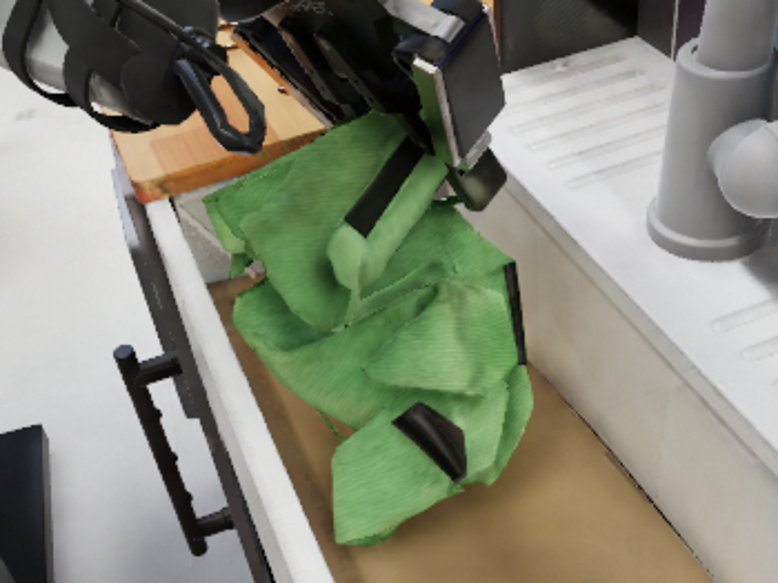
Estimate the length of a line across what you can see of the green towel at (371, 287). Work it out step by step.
Physical size ≈ 15.2 cm
Opposite edges: (304, 146), (465, 484)
Size in pixels = √((465 - 304)² + (484 - 146)²) = 374 px
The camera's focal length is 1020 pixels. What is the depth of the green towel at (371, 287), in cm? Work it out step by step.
Depth = focal length × physical size / size in pixels = 1020 × 15.2 / 374 = 41.5 cm
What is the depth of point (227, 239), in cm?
41.1
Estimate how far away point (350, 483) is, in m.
0.423
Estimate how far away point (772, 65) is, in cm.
36.1
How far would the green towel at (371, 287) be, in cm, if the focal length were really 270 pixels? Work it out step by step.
Depth = focal length × physical size / size in pixels = 270 × 15.2 / 374 = 11.0 cm
